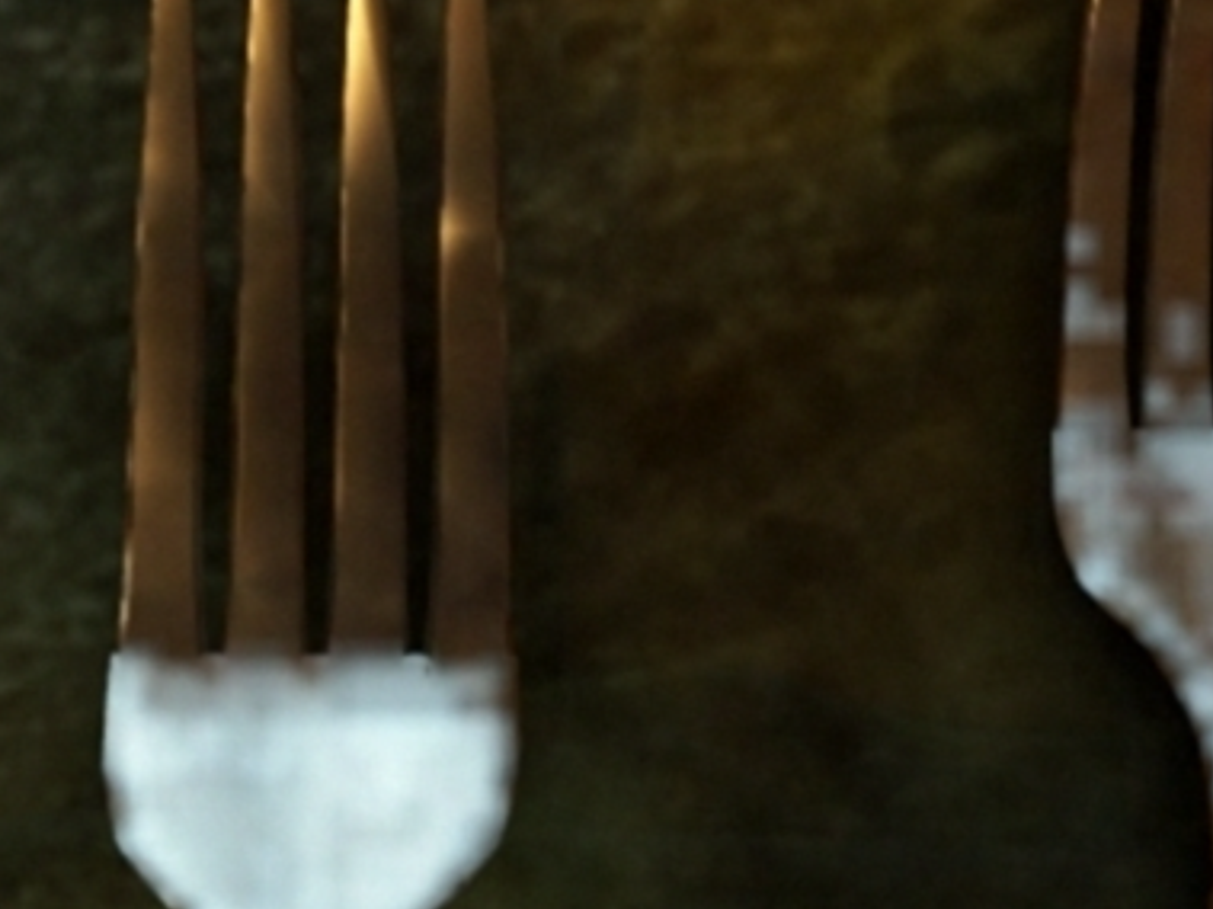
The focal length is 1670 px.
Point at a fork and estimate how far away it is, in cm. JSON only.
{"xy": [340, 868], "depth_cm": 9.7}
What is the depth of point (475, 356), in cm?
10.0
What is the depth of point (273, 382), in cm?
10.0
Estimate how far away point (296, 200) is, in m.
0.098
